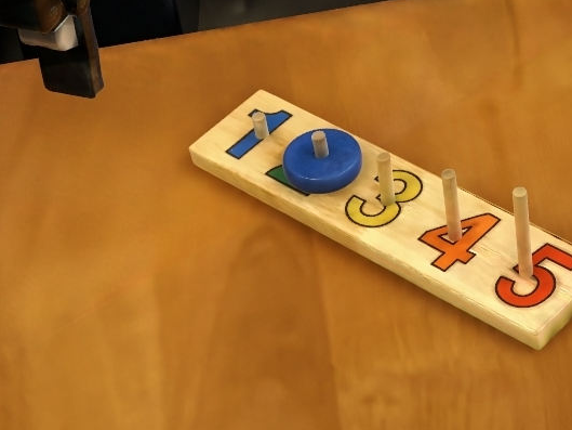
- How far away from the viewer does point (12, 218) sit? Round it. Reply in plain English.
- Looks like 102 centimetres.
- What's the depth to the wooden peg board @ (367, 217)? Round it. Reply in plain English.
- Somewhere near 97 centimetres.
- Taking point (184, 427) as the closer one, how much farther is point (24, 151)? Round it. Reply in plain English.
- Approximately 15 centimetres.
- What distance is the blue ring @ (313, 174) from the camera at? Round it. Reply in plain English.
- I'd say 98 centimetres.
